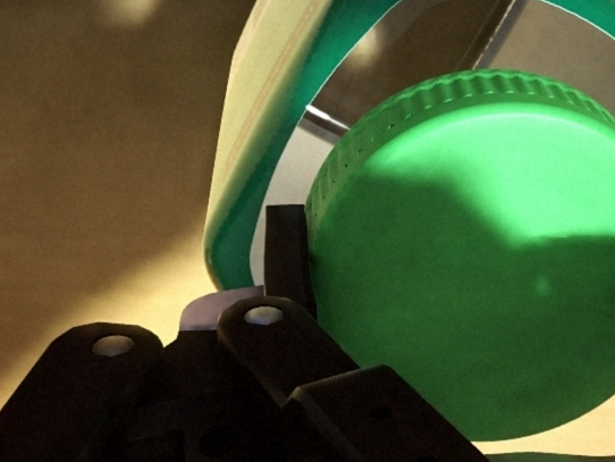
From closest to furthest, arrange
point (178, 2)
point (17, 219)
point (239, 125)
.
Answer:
point (239, 125) < point (178, 2) < point (17, 219)

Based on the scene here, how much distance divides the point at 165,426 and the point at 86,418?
0.016 meters

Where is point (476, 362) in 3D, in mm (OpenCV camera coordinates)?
(26, 21, 152)

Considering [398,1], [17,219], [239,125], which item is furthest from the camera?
[17,219]

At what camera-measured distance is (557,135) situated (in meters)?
0.137

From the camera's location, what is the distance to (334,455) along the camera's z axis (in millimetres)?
92

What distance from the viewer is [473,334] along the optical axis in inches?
5.90

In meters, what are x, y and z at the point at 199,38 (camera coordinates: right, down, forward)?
(-0.037, -0.065, 0.329)

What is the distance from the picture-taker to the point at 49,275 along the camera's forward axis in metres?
0.364

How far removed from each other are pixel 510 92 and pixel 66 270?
0.255 m

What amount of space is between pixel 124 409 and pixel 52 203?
25.7cm

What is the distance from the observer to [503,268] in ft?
0.476

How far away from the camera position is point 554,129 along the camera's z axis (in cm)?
13.7

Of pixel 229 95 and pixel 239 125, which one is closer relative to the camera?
pixel 239 125

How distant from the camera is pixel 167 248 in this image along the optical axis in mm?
361

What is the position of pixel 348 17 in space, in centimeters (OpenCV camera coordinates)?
(0.7, -3.6, 16.4)

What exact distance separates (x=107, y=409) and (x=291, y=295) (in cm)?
3.5

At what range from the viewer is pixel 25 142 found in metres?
0.343

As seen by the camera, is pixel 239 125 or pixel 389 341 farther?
pixel 239 125

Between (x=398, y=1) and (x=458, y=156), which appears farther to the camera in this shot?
(x=398, y=1)

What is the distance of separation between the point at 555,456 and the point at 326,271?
54mm

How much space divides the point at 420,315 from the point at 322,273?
0.017 metres

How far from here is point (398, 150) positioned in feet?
0.451
